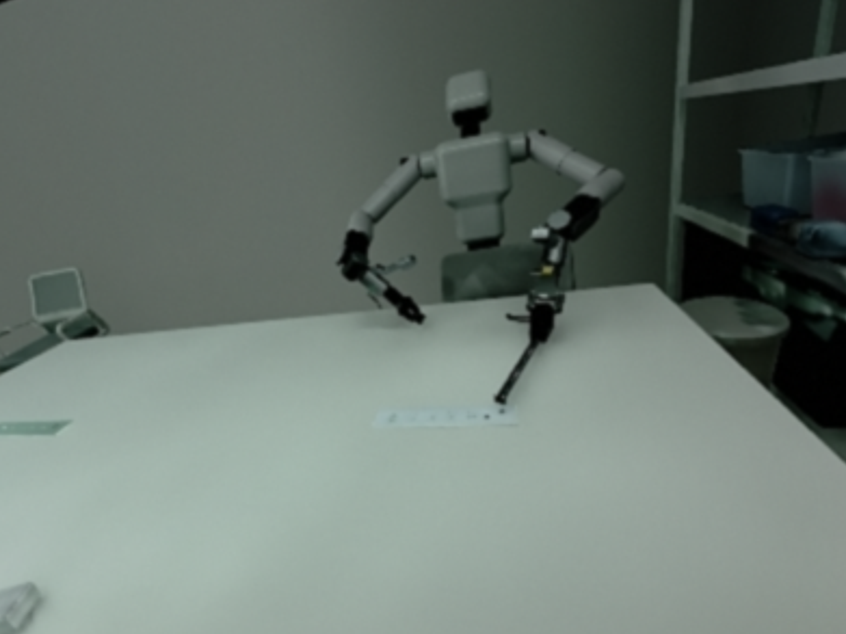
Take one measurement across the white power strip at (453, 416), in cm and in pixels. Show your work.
Real size ≈ 29.3 cm
Opposite edges: (376, 419), (516, 415)
Size in pixels = √((516 - 376)² + (419 - 415)²) = 140 px
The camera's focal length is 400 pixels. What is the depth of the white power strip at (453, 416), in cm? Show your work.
Distance = focal length · real size / size in pixels = 400 · 29.3 / 140 = 83.7 cm
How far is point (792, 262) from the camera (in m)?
1.306
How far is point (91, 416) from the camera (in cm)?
112.5
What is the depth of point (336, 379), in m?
1.058
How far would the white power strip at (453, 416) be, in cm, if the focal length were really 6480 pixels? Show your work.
Distance = focal length · real size / size in pixels = 6480 · 29.3 / 140 = 1356.2 cm
